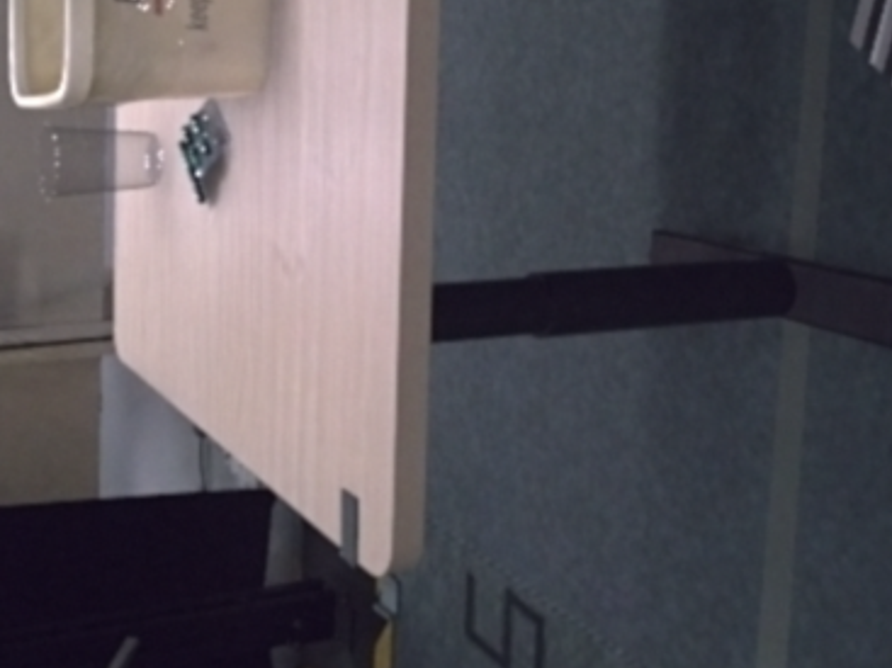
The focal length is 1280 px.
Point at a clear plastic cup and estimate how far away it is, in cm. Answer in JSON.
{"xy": [69, 173], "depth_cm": 109.6}
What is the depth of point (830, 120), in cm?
123.4
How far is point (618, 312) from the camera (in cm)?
114.0
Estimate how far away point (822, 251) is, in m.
1.245
